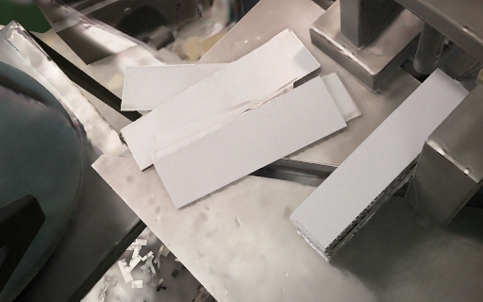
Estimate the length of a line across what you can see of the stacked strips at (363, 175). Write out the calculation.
Real size ≈ 16.2 cm
Opposite edges: (307, 232), (457, 82)
Size in the image = √((457 − 307)² + (232 − 82)²) = 212 px
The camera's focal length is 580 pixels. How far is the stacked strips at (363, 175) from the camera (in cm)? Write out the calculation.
Depth = focal length × real size / size in the image = 580 × 16.2 / 212 = 44.3 cm
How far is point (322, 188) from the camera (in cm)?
43.7
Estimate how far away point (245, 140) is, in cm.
54.5
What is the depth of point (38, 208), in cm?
18.0
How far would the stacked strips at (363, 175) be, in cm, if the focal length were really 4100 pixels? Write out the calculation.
Depth = focal length × real size / size in the image = 4100 × 16.2 / 212 = 313.3 cm
